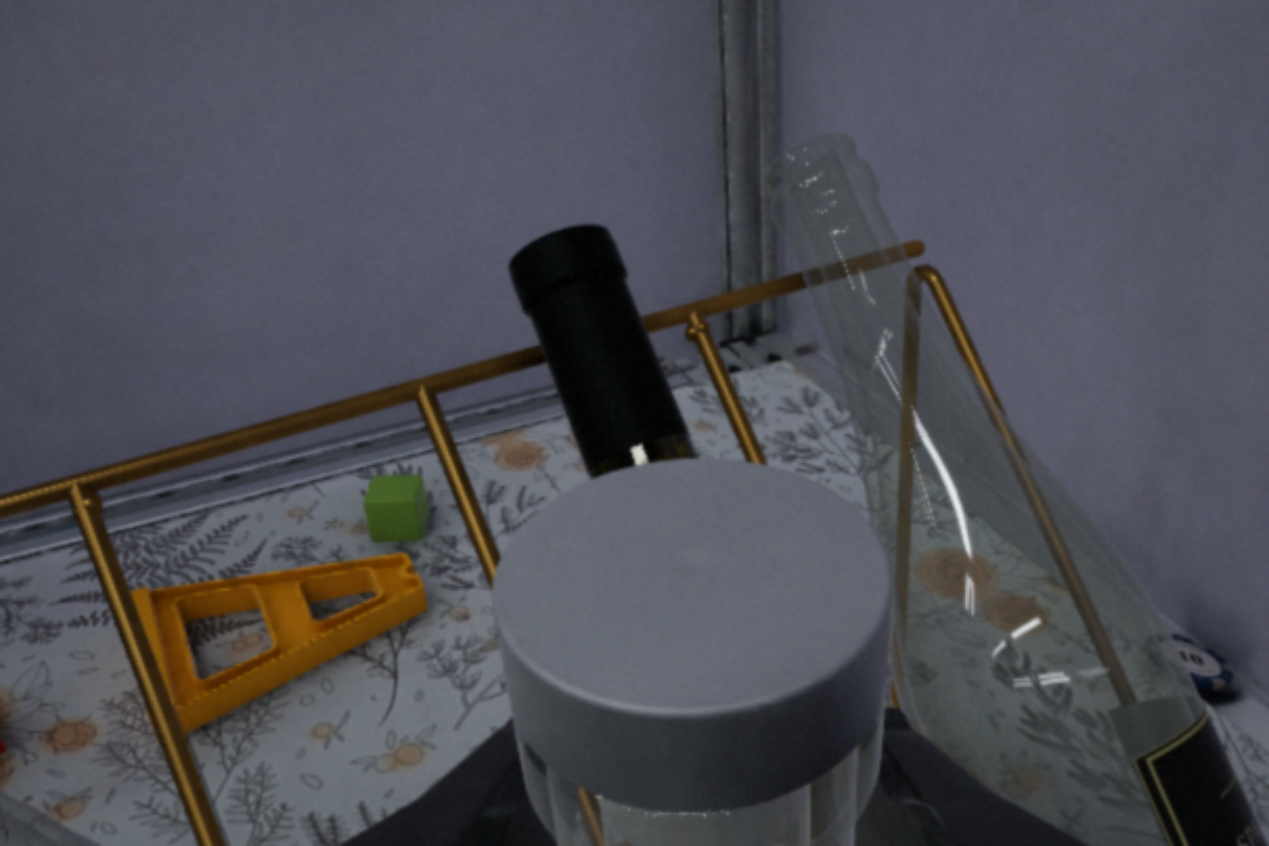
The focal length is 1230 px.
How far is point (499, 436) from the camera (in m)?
0.718
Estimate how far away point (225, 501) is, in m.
0.694
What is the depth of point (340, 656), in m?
0.560
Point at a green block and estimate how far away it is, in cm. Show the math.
Position in the image: (392, 516)
Edge pixels: (395, 475), (395, 541)
Span in the image = 541 - 475 = 66 px
True span ≈ 3.4 cm
Distance from the camera = focal length × true span / span in the image = 1230 × 3.4 / 66 = 63.4 cm
